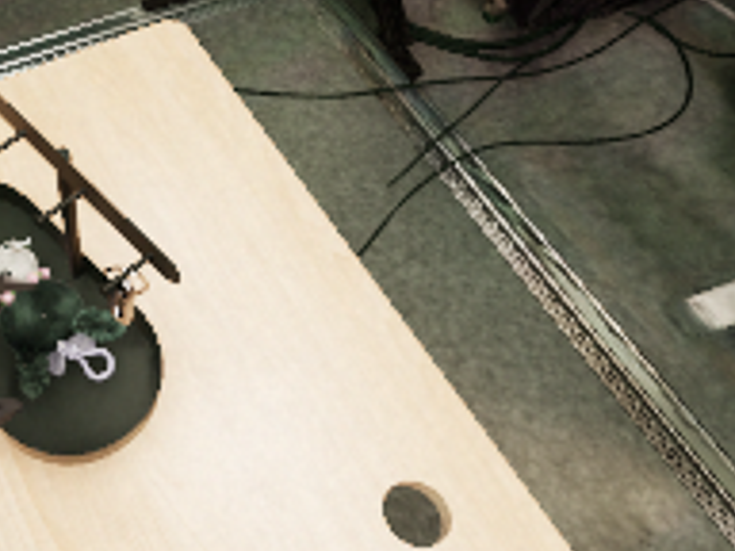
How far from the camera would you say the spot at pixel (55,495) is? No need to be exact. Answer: ~53 cm
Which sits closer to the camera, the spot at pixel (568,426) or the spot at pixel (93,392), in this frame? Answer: the spot at pixel (93,392)
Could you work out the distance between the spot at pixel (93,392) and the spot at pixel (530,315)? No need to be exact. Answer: ~107 cm
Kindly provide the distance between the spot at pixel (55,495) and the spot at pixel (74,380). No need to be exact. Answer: ~10 cm
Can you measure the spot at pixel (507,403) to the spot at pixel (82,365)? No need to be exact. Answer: ~97 cm
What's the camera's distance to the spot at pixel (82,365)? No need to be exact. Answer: ~58 cm
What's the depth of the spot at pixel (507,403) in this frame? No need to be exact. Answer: ~144 cm
